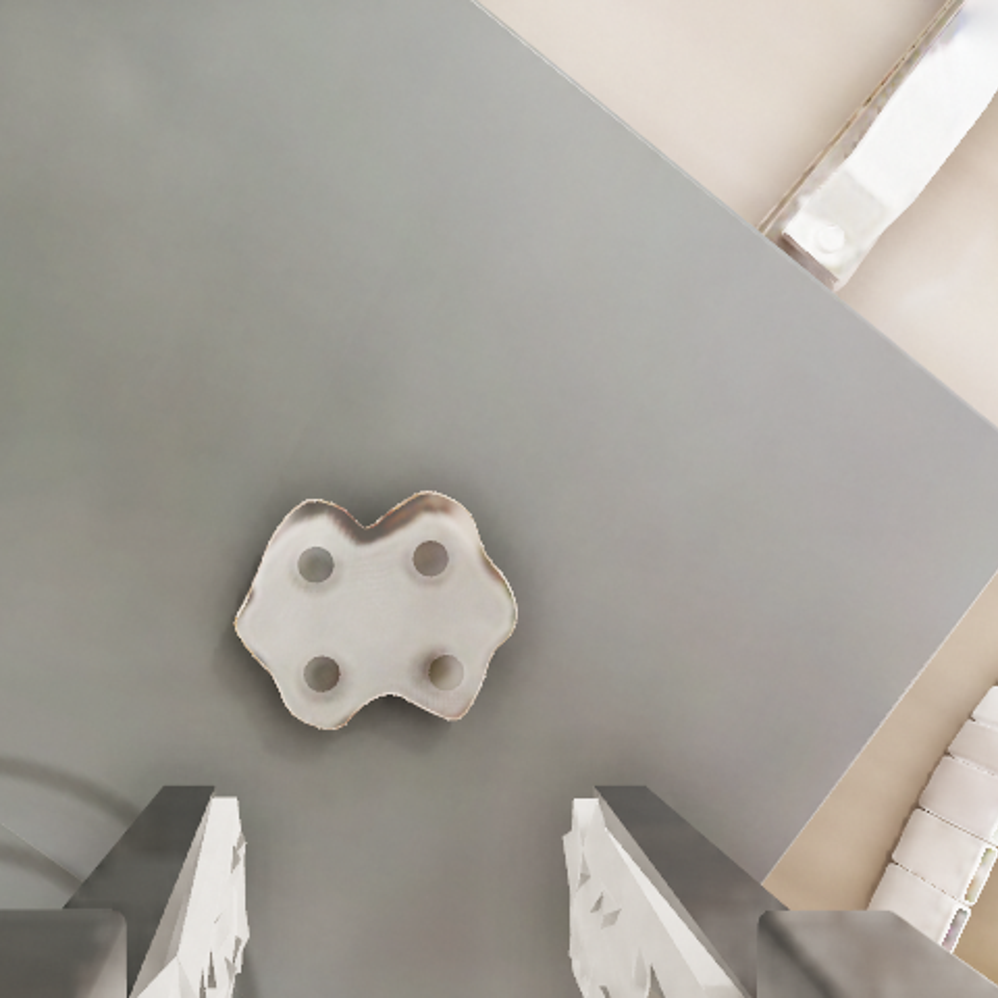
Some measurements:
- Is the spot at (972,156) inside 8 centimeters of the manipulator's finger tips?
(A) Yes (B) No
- (B) No
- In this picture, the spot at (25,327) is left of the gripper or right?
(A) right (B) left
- (B) left
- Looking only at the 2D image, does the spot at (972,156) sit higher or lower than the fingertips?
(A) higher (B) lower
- (A) higher
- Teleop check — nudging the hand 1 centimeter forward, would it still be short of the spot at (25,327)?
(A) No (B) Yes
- (B) Yes
